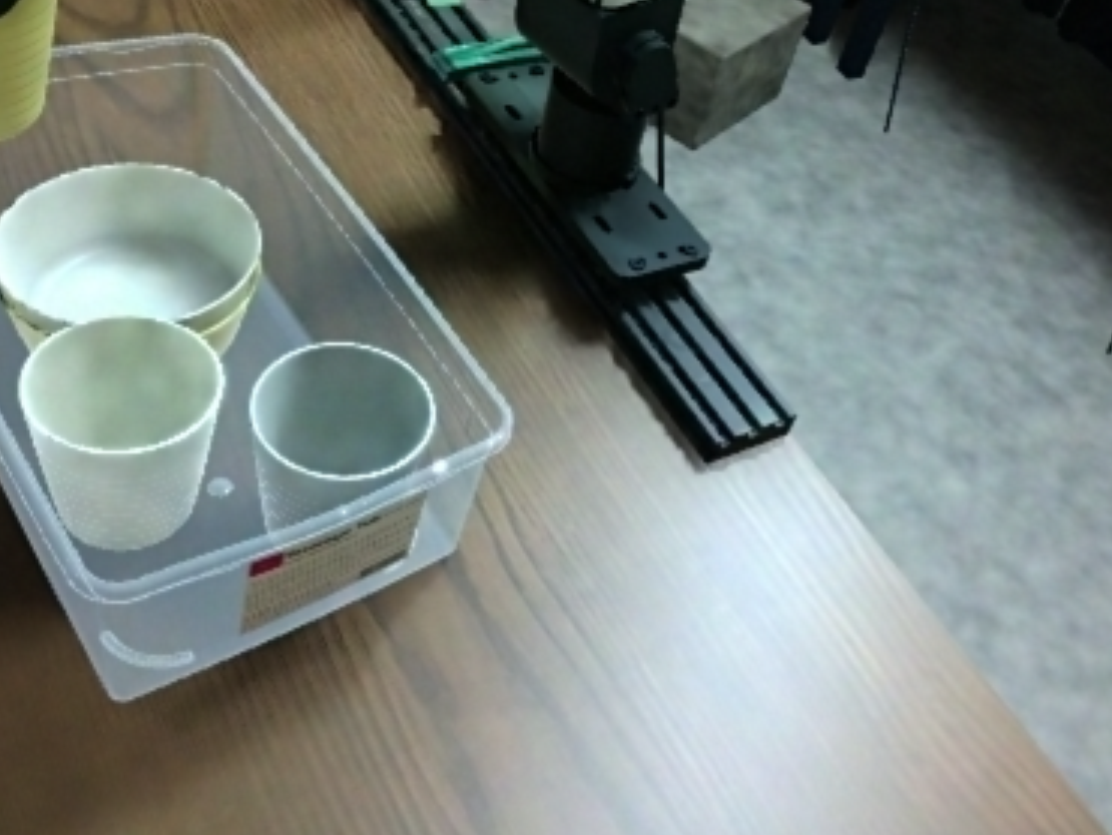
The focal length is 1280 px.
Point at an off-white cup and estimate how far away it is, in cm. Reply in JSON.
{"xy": [148, 382], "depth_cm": 57.3}
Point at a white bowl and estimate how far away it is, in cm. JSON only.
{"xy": [82, 226], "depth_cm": 65.1}
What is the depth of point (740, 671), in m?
0.613
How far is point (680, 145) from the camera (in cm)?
219.6
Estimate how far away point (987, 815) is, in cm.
59.5
